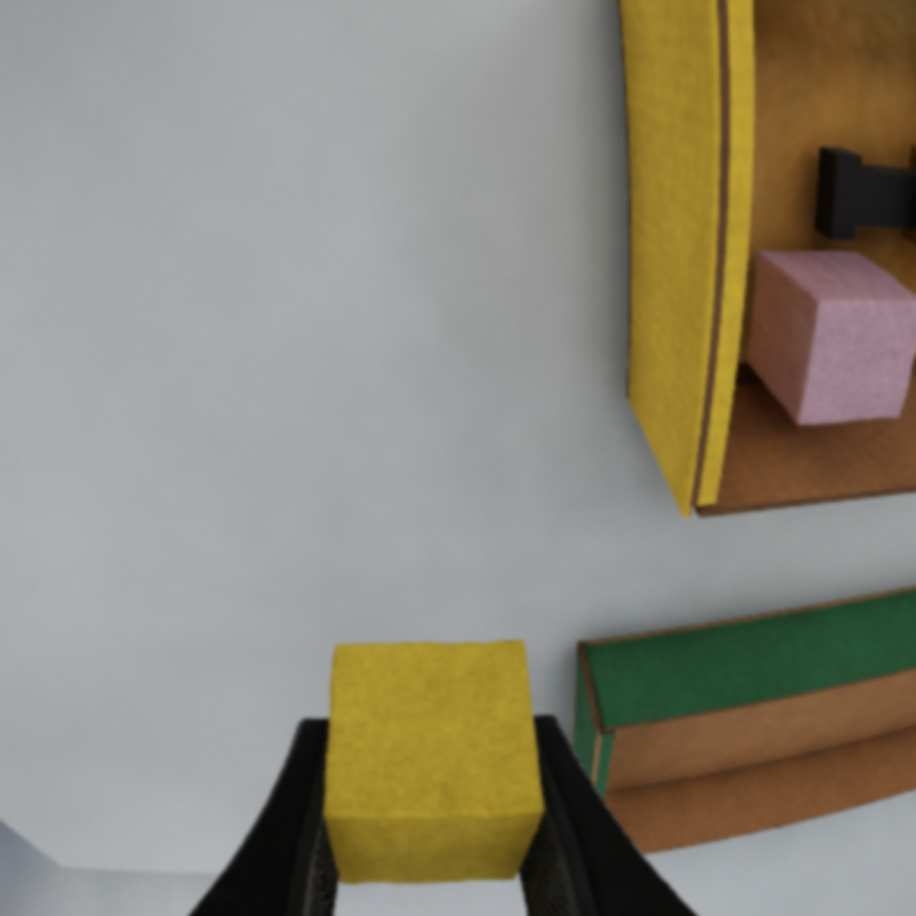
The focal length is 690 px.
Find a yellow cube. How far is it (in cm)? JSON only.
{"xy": [415, 724], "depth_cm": 11.1}
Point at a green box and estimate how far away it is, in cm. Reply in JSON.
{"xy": [720, 749], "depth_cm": 34.8}
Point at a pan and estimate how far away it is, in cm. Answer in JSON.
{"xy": [894, 193], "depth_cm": 12.8}
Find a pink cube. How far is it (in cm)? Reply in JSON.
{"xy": [804, 344], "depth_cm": 14.1}
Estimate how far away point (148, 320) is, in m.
0.185
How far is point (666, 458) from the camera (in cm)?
16.9
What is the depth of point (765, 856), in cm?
39.8
